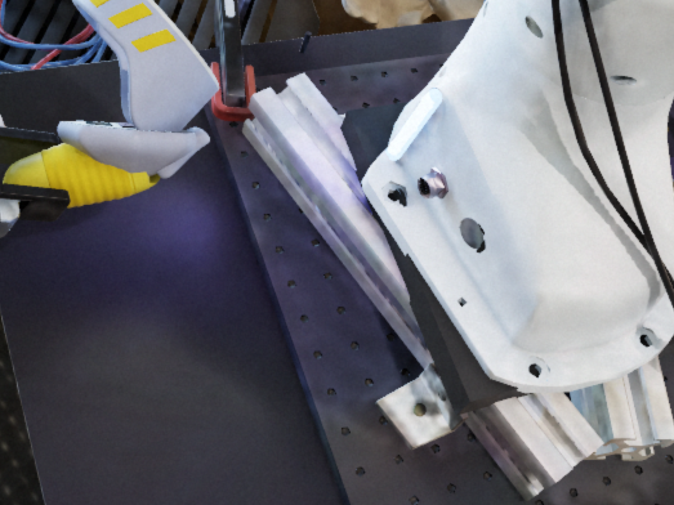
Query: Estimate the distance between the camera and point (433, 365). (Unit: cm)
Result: From the lens, point (433, 365) is about 57.2 centimeters away.
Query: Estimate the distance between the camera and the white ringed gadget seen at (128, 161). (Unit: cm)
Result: From the lens, the white ringed gadget seen at (128, 161) is about 46.6 centimeters away.
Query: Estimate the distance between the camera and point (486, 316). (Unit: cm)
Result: From the lens, point (486, 316) is about 54.8 centimeters away.
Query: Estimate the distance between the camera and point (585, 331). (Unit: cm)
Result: From the lens, point (585, 331) is about 53.1 centimeters away.
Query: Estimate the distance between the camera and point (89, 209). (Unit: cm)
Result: From the lens, point (89, 209) is about 61.1 centimeters away.
